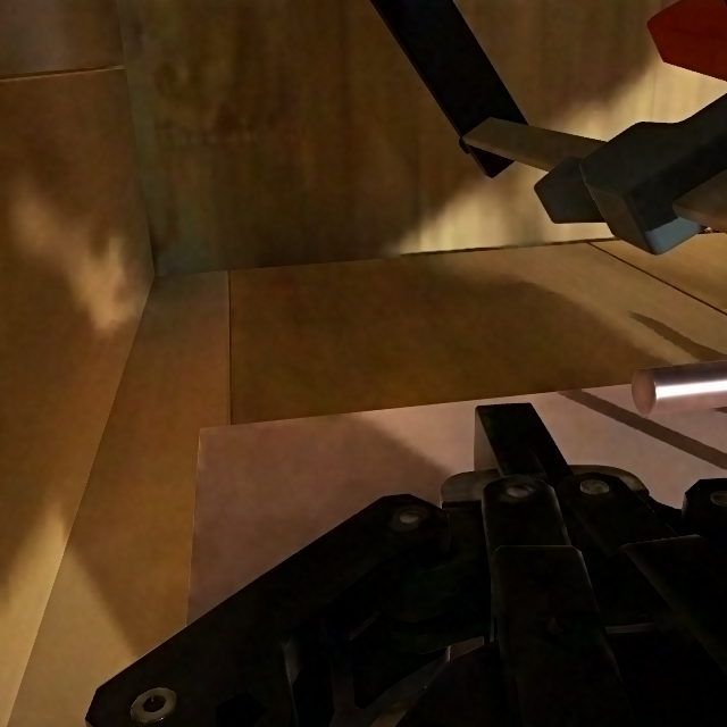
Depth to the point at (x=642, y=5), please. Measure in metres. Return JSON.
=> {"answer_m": 0.951}
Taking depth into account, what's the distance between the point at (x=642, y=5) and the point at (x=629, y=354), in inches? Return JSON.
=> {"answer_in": 22.5}
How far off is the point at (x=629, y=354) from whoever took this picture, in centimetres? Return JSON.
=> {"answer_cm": 59.9}
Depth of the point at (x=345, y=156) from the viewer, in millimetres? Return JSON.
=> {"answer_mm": 959}
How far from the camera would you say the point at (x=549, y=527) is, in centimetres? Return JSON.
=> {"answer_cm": 11.4}
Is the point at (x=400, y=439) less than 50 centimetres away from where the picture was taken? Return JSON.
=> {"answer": true}
